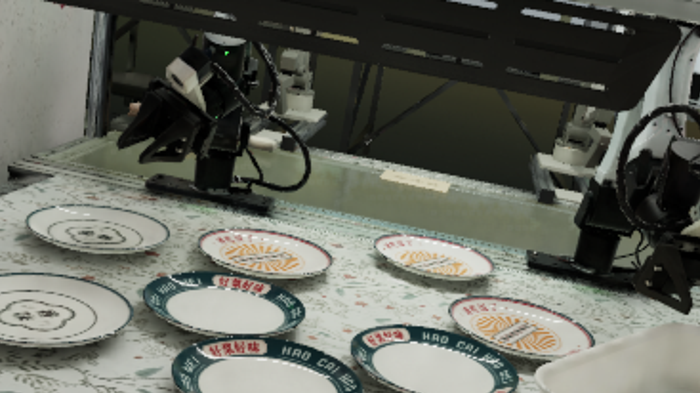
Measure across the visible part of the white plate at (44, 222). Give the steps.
Physical size ≈ 17.9 cm
Opposite edges: (25, 221), (169, 237)
Size in pixels = sqrt((169 - 25)^2 + (237 - 221)^2) = 145 px
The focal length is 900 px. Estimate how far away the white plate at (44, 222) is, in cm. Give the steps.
Distance from the camera = focal length * physical size / size in pixels = 900 * 17.9 / 145 = 111.1 cm
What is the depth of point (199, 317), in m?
0.975
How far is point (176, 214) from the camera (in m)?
1.334
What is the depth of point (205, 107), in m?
1.145
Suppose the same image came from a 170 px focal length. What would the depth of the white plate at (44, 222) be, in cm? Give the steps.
Distance from the camera = focal length * physical size / size in pixels = 170 * 17.9 / 145 = 21.0 cm
